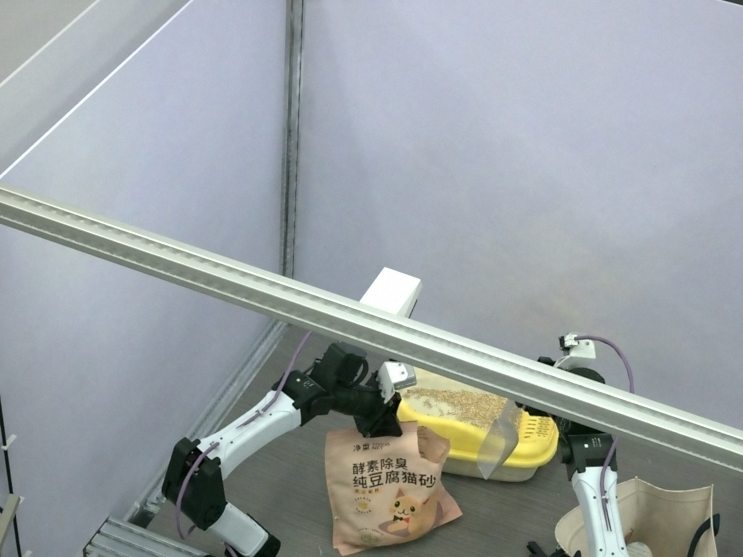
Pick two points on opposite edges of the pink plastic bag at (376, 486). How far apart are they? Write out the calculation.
Real size ≈ 21.0 cm
Edge pixels: (328, 494), (440, 476)
Size in the image = sqrt((440 - 328)^2 + (494 - 476)^2) = 113 px
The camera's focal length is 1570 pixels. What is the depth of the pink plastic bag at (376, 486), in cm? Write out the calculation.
Depth = focal length * real size / size in the image = 1570 * 21.0 / 113 = 291.8 cm
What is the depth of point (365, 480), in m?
2.844
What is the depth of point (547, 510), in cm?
305.0
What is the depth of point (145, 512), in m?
3.001
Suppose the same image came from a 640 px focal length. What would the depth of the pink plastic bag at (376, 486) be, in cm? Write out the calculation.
Depth = focal length * real size / size in the image = 640 * 21.0 / 113 = 118.9 cm
